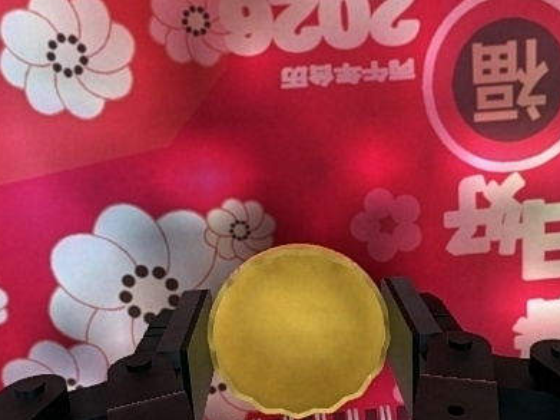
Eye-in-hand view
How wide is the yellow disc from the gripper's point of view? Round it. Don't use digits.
Five centimetres.

